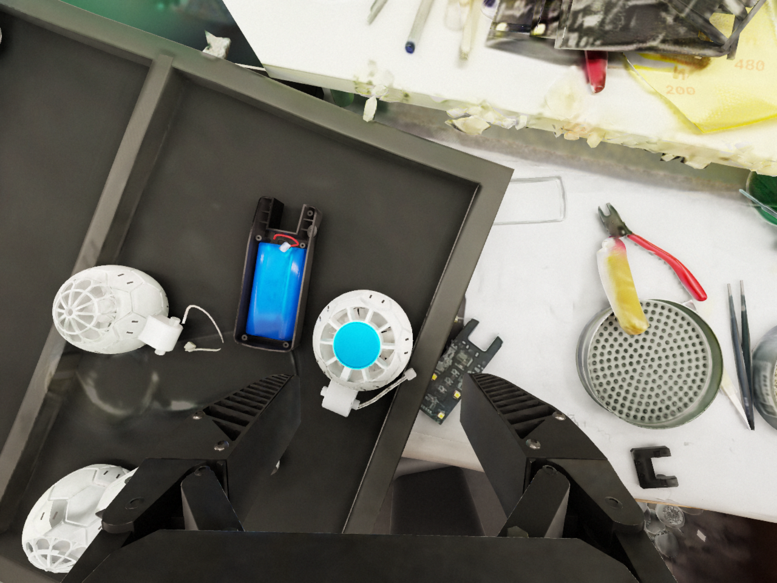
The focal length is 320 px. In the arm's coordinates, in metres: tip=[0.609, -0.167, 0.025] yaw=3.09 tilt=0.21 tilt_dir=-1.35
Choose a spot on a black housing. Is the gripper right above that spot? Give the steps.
Black housing: pixel (271, 327)
Spot straight below the gripper: (385, 370)
Error right in the picture ≈ -0.085 m
Error up in the picture ≈ 0.022 m
Picture right, in the arm's axes = (cos(yaw), sin(yaw)) = (cos(3.09), sin(3.09)) = (-0.999, 0.052)
Picture up, in the arm's axes = (-sin(yaw), cos(yaw)) = (-0.052, -0.999)
Move = error right * picture right + error up * picture up = -0.085 * (-0.999, 0.052) + 0.022 * (-0.052, -0.999) = (0.084, -0.026) m
Target = tip + move = (0.609, -0.167) + (0.084, -0.026) = (0.693, -0.193) m
Length of the move = sqrt(0.084^2 + (-0.026)^2) = 0.088 m
Lined up (within 0.02 m)? 0.088 >= 0.02, so no
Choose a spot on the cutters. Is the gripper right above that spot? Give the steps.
Cutters: pixel (629, 319)
Spot straight below the gripper: (385, 370)
Error right in the picture ≈ 0.198 m
Error up in the picture ≈ 0.027 m
Picture right, in the arm's axes = (cos(yaw), sin(yaw)) = (cos(3.09), sin(3.09)) = (-0.999, 0.052)
Picture up, in the arm's axes = (-sin(yaw), cos(yaw)) = (-0.052, -0.999)
Move = error right * picture right + error up * picture up = 0.198 * (-0.999, 0.052) + 0.027 * (-0.052, -0.999) = (-0.199, -0.017) m
Target = tip + move = (0.609, -0.167) + (-0.199, -0.017) = (0.410, -0.184) m
Length of the move = sqrt((-0.199)^2 + (-0.017)^2) = 0.200 m
Lined up (within 0.02 m)? 0.200 >= 0.02, so no
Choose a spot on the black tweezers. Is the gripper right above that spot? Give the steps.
Black tweezers: pixel (746, 395)
Spot straight below the gripper: (385, 370)
Error right in the picture ≈ 0.325 m
Error up in the picture ≈ -0.045 m
Picture right, in the arm's axes = (cos(yaw), sin(yaw)) = (cos(3.09), sin(3.09)) = (-0.999, 0.052)
Picture up, in the arm's axes = (-sin(yaw), cos(yaw)) = (-0.052, -0.999)
Move = error right * picture right + error up * picture up = 0.325 * (-0.999, 0.052) + (-0.045) * (-0.052, -0.999) = (-0.322, 0.062) m
Target = tip + move = (0.609, -0.167) + (-0.322, 0.062) = (0.287, -0.105) m
Length of the move = sqrt((-0.322)^2 + 0.062^2) = 0.328 m
Lined up (within 0.02 m)? 0.328 >= 0.02, so no
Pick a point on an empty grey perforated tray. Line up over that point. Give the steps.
Empty grey perforated tray: pixel (684, 344)
Spot straight below the gripper: (385, 370)
Error right in the picture ≈ 0.266 m
Error up in the picture ≈ 0.003 m
Picture right, in the arm's axes = (cos(yaw), sin(yaw)) = (cos(3.09), sin(3.09)) = (-0.999, 0.052)
Picture up, in the arm's axes = (-sin(yaw), cos(yaw)) = (-0.052, -0.999)
Move = error right * picture right + error up * picture up = 0.266 * (-0.999, 0.052) + 0.003 * (-0.052, -0.999) = (-0.266, 0.011) m
Target = tip + move = (0.609, -0.167) + (-0.266, 0.011) = (0.343, -0.156) m
Length of the move = sqrt((-0.266)^2 + 0.011^2) = 0.266 m
Lined up before the move (within 0.02 m)? 0.266 >= 0.02, so no
